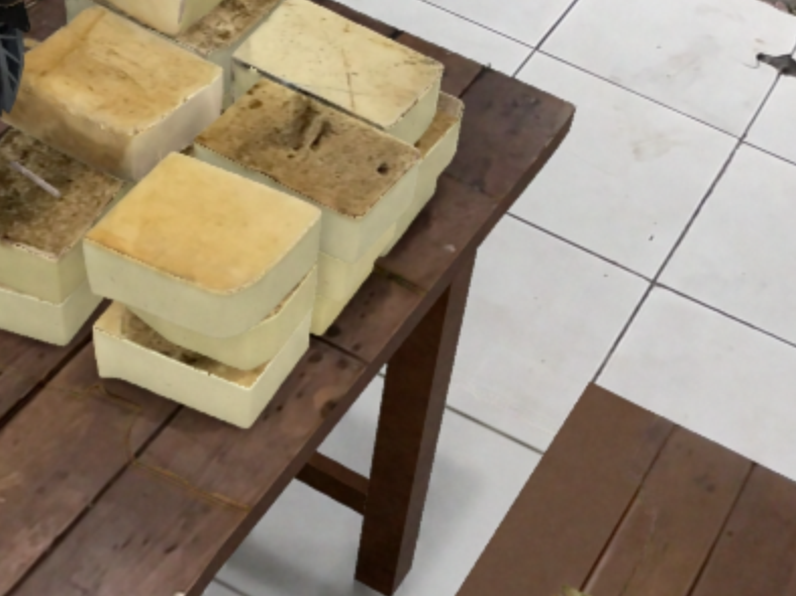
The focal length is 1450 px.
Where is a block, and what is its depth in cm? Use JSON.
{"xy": [51, 326], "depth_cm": 106.2}
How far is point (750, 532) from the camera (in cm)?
143.2
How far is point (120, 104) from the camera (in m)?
1.049
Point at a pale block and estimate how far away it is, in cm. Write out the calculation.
Position in the image: (366, 73)
Edge pixels: (241, 44), (438, 88)
Apparent size = √((438 - 241)² + (88 - 44)²) = 202 px
Real size ≈ 15.4 cm
Distance from the camera = focal length · real size / apparent size = 1450 · 15.4 / 202 = 110.5 cm
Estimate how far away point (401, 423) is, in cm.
157.9
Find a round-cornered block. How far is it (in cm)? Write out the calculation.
Position in the image: (237, 227)
Edge pixels: (108, 212), (296, 284)
Apparent size = √((296 - 108)² + (284 - 212)²) = 201 px
Real size ≈ 13.5 cm
Distance from the camera = focal length · real size / apparent size = 1450 · 13.5 / 201 = 97.4 cm
